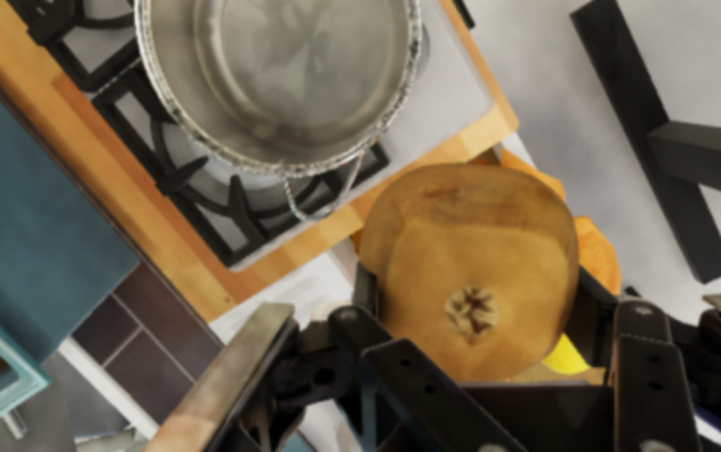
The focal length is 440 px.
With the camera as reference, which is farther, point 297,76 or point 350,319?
point 297,76

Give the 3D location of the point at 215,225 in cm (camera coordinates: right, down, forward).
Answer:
(-10.2, -0.1, 31.6)

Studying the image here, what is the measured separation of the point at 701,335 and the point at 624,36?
82.3cm

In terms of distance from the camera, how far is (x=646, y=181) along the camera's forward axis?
33.94 inches

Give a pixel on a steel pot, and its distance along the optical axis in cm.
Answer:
(279, 18), 24.8 cm

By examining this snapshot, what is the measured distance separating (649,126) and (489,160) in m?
0.604

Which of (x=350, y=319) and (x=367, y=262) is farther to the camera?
(x=367, y=262)

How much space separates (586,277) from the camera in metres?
0.138

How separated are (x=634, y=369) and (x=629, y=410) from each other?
0.013 m

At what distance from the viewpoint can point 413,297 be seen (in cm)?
13.9

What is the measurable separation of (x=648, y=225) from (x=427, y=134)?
818mm

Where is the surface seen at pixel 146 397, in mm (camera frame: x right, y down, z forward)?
(-129, 104, 274)

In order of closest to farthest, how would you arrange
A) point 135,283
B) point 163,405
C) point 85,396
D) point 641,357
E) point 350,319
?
point 641,357 → point 350,319 → point 163,405 → point 135,283 → point 85,396

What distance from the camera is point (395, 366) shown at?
3.51 inches

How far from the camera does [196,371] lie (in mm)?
321

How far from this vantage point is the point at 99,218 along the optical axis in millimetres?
279

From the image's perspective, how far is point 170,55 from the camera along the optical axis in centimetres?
22.1

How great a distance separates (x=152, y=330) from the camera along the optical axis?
1.007ft
